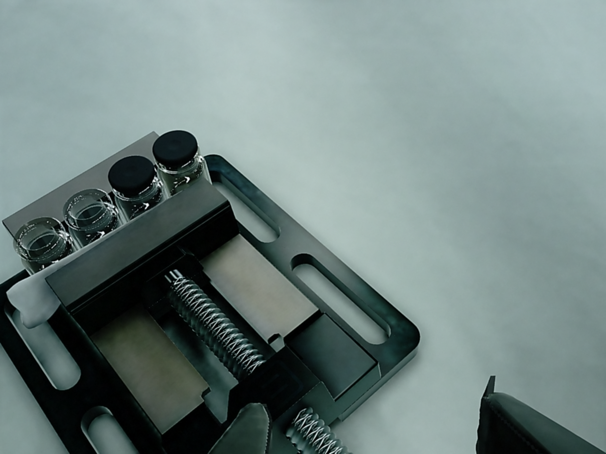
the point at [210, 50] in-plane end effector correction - 7.0 centimeters left, 1.9 centimeters up
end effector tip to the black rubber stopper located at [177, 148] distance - 19.0 centimeters
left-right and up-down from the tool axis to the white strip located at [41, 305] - 11.5 centimeters left, 5.6 centimeters down
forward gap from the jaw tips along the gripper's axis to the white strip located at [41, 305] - 14.1 centimeters
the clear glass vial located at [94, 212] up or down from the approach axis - down
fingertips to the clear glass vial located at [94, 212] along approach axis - 17.4 centimeters
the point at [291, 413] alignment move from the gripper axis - 1.5 centimeters left, 6.9 centimeters down
